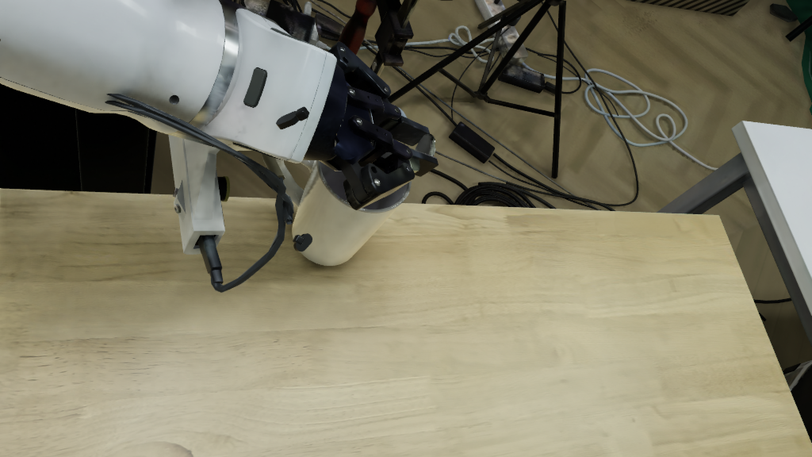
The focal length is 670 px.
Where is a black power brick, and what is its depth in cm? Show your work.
Location: (461, 139)
Opposite edges: (454, 129), (490, 156)
Span in pixels = √((490 - 454)² + (156 - 129)²) = 45 px
True span ≈ 11.4 cm
Depth = focal length × true span / span in pixels = 670 × 11.4 / 45 = 169.7 cm
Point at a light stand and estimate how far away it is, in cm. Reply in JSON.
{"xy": [485, 87], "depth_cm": 174.6}
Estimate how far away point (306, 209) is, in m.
0.591
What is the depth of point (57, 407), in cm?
51.1
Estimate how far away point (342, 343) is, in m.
0.620
